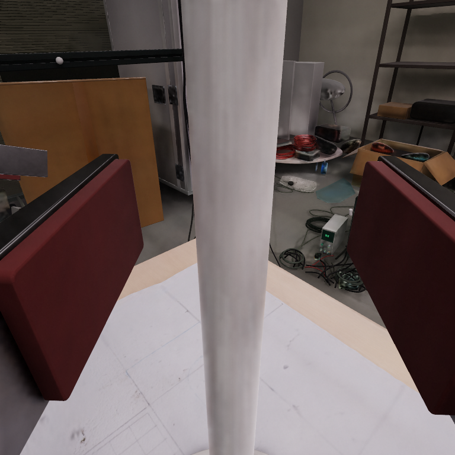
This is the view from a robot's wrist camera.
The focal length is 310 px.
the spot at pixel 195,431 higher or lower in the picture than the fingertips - Lower
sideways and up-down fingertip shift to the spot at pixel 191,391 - Left 5.6 cm, down 34.3 cm
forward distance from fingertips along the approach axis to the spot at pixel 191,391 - 17.1 cm
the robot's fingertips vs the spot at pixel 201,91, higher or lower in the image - Lower
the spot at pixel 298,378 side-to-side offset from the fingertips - Right 8.1 cm
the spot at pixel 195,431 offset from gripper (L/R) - Left 4.6 cm
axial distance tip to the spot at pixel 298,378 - 19.3 cm
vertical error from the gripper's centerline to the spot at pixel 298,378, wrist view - Down 34.1 cm
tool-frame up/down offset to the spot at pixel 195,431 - Down 34.3 cm
